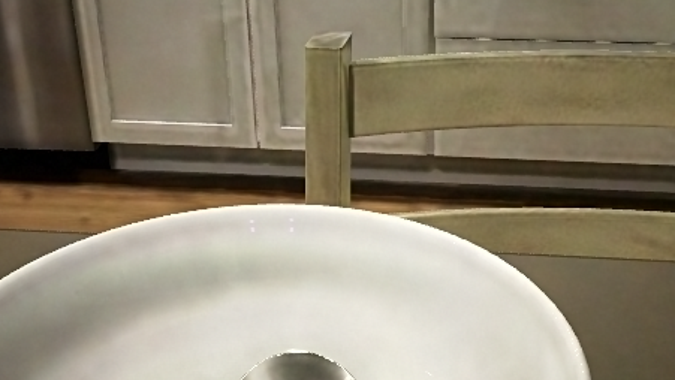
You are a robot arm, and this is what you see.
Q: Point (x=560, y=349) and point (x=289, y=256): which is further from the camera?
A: point (x=289, y=256)
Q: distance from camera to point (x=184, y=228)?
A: around 31.1 centimeters
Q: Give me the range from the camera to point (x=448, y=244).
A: around 29.3 centimeters
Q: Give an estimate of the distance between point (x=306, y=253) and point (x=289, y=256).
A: around 0.5 centimeters
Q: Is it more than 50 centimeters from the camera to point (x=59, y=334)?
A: no
